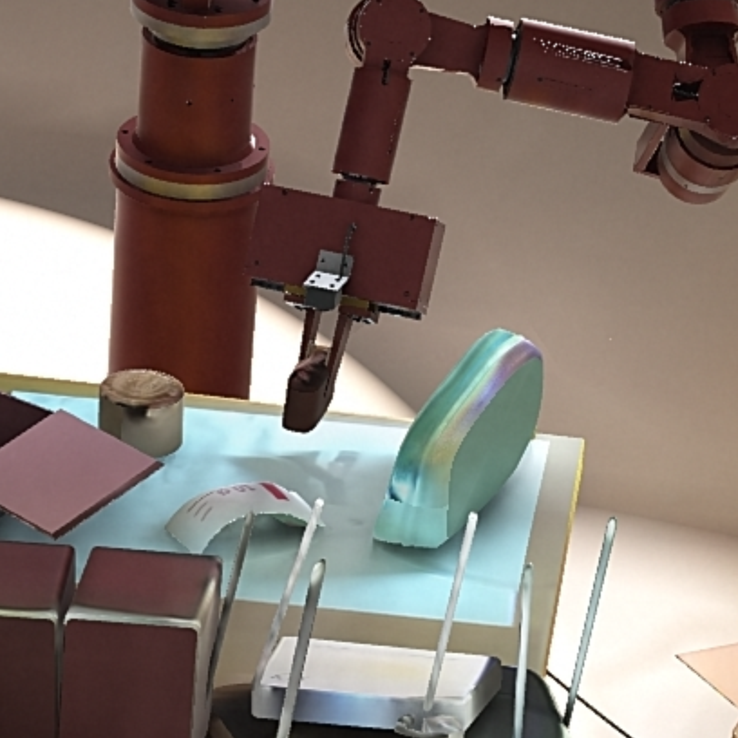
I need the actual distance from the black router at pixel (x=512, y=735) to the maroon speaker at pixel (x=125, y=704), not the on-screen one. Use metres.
about 0.29 meters

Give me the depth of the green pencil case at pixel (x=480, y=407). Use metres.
about 4.29 meters

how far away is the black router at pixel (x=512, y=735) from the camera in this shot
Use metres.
about 4.02 meters

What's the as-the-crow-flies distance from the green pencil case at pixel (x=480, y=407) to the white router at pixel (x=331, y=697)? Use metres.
about 0.39 meters

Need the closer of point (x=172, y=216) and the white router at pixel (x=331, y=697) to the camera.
the white router at pixel (x=331, y=697)

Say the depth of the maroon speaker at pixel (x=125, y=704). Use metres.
about 3.94 meters

